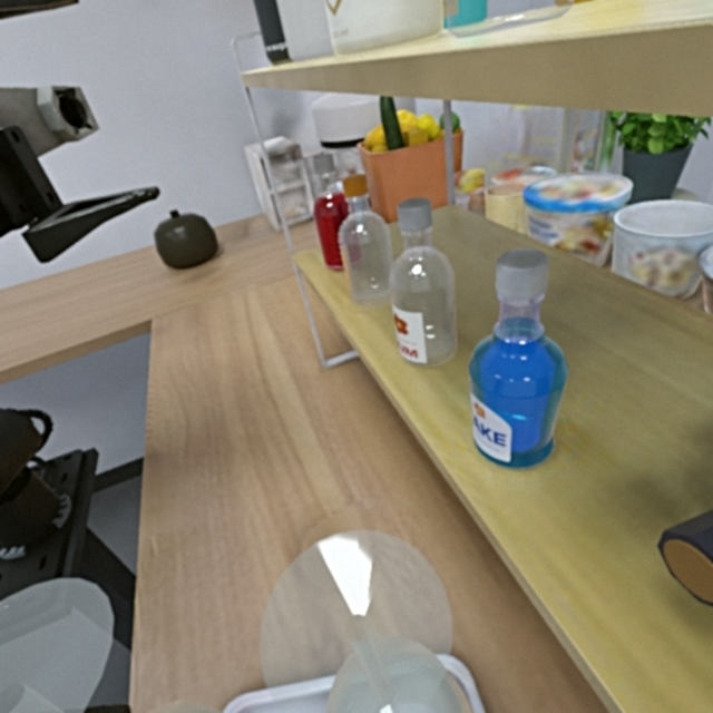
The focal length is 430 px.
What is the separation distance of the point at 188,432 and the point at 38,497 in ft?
0.520

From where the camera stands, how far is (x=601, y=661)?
14.4 cm

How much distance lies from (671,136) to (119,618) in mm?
1545

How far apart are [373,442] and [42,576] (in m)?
0.333

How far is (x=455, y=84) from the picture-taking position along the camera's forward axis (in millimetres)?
102

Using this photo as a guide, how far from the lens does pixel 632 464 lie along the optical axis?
0.200m

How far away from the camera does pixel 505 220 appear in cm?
71.9

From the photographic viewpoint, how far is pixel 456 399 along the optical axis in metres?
0.254

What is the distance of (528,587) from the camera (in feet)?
0.554

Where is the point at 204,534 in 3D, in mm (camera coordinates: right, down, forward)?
(-146, 170, 409)

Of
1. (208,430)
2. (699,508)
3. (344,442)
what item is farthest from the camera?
(208,430)

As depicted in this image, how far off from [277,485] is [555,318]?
0.306 metres

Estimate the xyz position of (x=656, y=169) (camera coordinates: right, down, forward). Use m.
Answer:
(0.832, -0.517, 1.184)

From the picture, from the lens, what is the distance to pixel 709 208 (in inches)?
21.70

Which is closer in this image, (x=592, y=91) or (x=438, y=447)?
(x=592, y=91)

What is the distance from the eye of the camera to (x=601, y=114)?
1268mm

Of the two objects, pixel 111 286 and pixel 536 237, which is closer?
pixel 536 237

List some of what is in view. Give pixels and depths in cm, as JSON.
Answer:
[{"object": "small clear bottle", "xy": [436, 343], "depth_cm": 26.8}, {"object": "dark rounded container", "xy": [183, 252], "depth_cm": 94.4}, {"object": "small blue bottle", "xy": [520, 362], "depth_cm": 17.6}]
